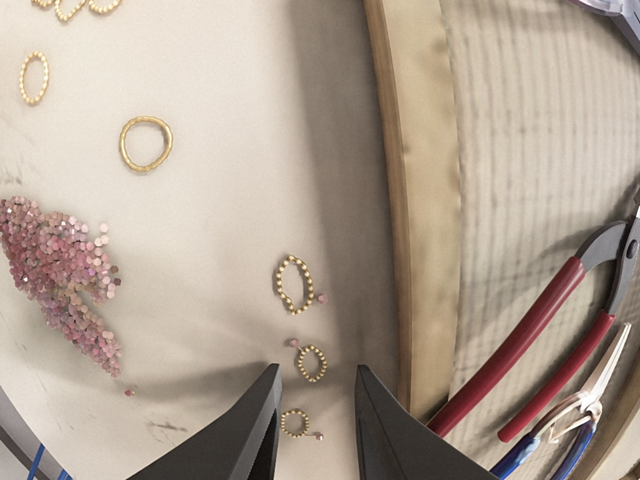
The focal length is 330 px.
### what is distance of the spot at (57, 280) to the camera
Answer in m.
0.095

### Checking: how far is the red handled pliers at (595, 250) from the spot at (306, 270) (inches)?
3.4

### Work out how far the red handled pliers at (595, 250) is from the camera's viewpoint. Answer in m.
0.073

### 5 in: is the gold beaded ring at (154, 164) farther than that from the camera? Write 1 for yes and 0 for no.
0

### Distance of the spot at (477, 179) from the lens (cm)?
7.9

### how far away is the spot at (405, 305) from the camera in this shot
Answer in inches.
3.2

